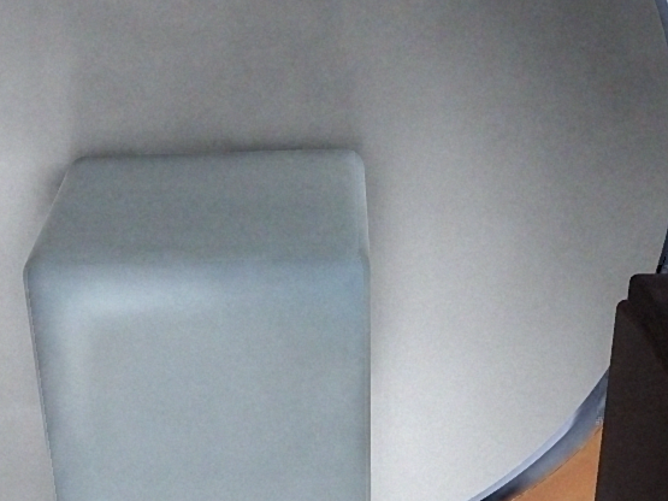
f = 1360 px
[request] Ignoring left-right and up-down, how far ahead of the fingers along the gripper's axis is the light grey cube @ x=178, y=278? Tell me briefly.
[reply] 0.010 meters forward.
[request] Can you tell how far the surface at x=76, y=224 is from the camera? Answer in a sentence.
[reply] It's about 0.100 meters away.
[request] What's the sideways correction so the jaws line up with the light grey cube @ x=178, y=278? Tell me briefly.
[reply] Probably 0.007 meters left.
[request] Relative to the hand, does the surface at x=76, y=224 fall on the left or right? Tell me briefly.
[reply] Should be left.
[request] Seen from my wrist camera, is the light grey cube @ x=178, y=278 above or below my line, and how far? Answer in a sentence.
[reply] The light grey cube @ x=178, y=278 is 0.007 meters up.
